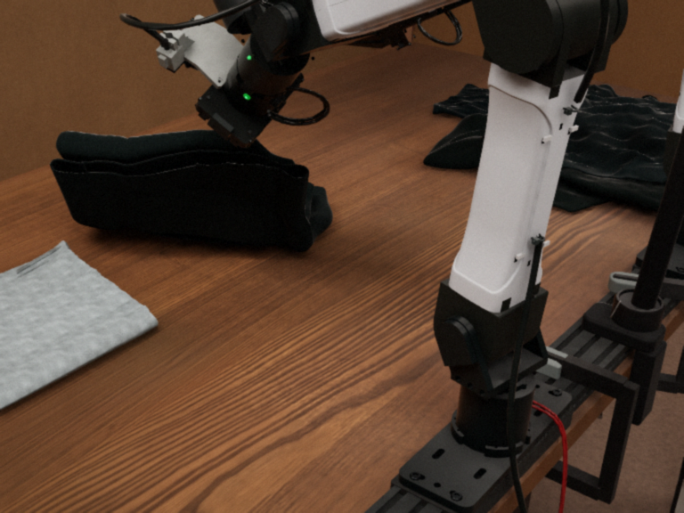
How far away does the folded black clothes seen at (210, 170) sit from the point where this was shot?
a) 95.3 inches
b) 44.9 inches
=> b
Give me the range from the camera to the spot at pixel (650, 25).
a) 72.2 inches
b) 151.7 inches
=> a
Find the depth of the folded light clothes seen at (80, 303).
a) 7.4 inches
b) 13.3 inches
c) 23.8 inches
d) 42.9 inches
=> d
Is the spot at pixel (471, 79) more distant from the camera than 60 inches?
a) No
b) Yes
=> b
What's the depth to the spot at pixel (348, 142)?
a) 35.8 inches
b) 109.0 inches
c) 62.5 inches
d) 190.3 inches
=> c
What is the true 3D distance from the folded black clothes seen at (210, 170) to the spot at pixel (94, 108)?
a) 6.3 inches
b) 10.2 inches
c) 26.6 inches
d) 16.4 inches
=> d
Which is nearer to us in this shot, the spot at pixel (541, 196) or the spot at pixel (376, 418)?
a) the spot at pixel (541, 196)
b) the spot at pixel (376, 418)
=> a
